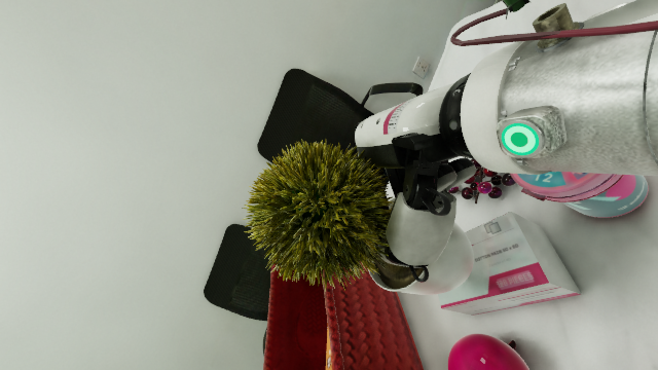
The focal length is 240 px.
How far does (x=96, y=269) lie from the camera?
3.463ft

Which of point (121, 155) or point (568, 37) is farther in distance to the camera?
point (121, 155)

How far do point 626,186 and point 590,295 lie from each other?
0.11m

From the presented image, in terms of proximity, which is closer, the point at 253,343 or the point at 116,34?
the point at 116,34

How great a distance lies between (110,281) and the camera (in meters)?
1.08

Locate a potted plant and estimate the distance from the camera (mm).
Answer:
(332,226), 160 mm

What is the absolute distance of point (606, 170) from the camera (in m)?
0.08

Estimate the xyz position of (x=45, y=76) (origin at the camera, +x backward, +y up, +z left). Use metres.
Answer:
(-0.881, 0.395, 1.032)

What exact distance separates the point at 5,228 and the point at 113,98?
64.6 centimetres

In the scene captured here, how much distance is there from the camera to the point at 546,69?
0.275 ft

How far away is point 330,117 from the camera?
1167mm

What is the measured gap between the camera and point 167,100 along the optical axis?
1.01m

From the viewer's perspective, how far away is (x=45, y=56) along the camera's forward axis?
34.24 inches

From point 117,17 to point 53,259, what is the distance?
1002mm

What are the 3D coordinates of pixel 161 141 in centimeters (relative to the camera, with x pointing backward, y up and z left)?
(-103.8, 18.8, 71.7)

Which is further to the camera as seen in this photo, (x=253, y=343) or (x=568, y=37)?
(x=253, y=343)

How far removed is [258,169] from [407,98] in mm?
918

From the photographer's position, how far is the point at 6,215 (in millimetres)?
923
